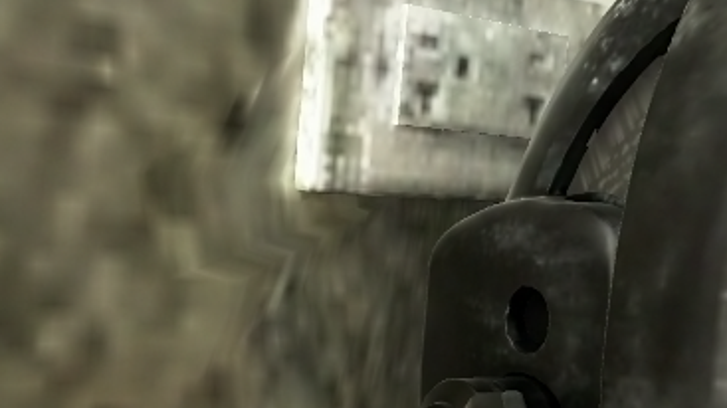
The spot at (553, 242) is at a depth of 24.4 cm.
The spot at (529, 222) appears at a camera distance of 25.2 cm.
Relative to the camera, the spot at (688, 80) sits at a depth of 18.4 cm.
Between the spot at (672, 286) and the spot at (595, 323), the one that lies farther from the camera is the spot at (595, 323).
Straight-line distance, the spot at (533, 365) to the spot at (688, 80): 8.2 cm.
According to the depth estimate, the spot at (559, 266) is 24.1 cm from the camera.
